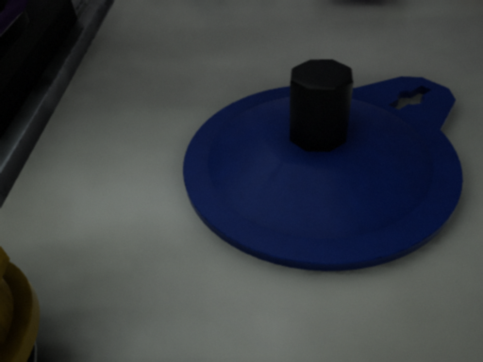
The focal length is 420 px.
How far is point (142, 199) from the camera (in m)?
0.154
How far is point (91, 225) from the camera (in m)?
0.147
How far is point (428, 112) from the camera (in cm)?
17.4
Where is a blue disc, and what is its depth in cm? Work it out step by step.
Location: (275, 169)
Endpoints: (183, 165), (461, 165)
Size in the image = 461 - 183 = 278 px
Actual size ≈ 10.1 cm
Distance from the camera = focal length × actual size / size in the image = 420 × 10.1 / 278 = 15.3 cm
